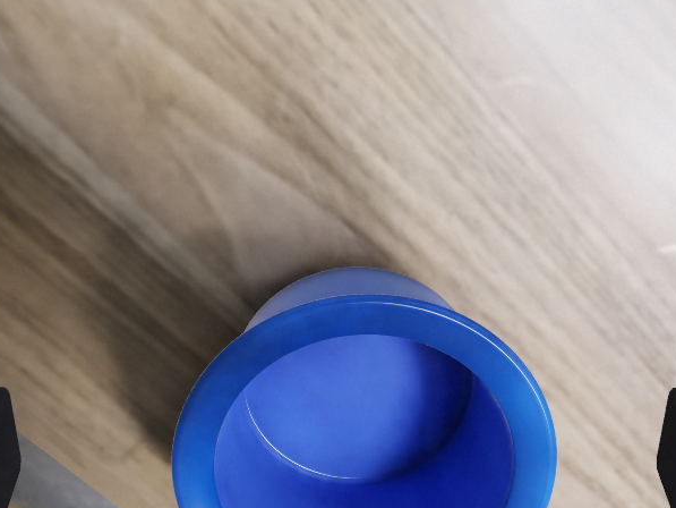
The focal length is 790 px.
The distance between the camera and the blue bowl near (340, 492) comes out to 0.210 m.
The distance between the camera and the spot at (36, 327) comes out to 0.201 m.
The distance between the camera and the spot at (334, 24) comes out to 0.181 m.
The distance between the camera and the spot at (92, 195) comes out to 0.191 m.
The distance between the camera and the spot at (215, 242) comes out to 0.195 m.
